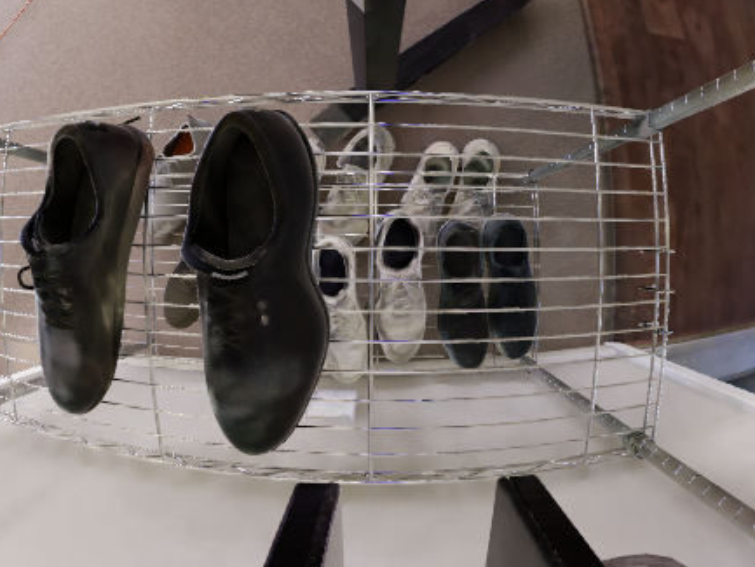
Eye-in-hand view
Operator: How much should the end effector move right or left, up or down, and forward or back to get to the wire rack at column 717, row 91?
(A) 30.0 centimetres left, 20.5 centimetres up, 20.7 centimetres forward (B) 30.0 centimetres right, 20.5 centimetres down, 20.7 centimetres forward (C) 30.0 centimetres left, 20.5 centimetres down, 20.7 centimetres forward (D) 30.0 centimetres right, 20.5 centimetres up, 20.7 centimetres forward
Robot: D
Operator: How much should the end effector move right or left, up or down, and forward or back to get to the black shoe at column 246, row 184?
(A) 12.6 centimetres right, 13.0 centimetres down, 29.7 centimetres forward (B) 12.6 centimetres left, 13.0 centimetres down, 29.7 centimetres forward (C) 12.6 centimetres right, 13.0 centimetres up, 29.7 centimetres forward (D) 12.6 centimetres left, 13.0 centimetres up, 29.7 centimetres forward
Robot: D
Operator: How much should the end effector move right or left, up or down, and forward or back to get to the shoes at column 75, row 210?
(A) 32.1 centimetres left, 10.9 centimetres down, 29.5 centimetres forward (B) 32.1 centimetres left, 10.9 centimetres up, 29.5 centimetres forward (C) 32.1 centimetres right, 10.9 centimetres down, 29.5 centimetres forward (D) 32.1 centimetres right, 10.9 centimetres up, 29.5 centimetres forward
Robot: B
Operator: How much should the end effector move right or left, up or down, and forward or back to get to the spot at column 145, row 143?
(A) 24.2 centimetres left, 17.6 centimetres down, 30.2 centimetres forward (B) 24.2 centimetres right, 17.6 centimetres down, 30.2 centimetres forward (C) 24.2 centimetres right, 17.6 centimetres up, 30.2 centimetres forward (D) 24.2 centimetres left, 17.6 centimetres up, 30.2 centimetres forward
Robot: D
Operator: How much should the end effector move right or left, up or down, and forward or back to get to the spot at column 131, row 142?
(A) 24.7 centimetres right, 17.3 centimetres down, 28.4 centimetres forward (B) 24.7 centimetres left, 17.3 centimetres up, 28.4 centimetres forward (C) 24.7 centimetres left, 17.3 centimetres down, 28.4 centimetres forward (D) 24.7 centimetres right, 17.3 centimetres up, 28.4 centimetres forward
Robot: B
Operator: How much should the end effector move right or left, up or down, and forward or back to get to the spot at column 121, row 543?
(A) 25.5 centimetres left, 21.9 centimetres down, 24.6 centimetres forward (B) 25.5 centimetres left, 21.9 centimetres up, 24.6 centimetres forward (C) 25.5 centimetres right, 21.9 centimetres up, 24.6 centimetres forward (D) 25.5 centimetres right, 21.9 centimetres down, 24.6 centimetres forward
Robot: A
